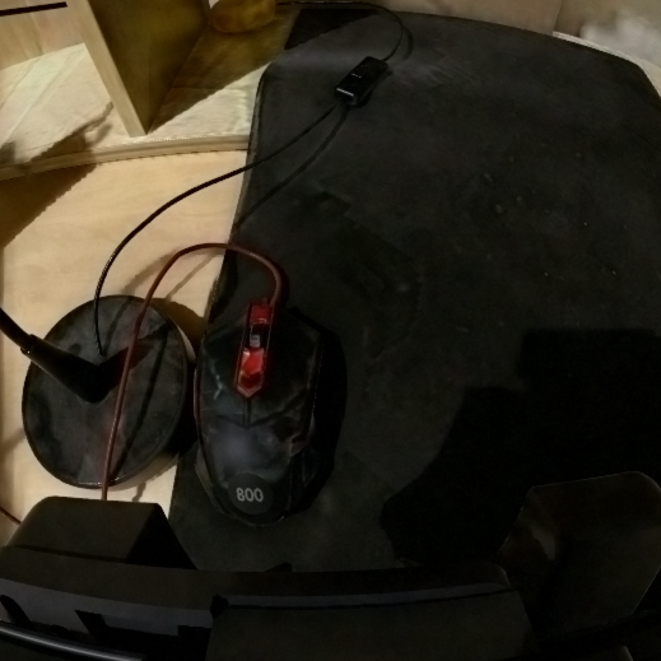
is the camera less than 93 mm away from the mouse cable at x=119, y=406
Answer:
no
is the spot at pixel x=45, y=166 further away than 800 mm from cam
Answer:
no
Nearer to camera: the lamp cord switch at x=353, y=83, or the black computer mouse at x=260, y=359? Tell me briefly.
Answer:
The black computer mouse, it seems.
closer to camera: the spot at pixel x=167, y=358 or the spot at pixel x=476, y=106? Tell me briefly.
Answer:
The spot at pixel x=167, y=358, I think.
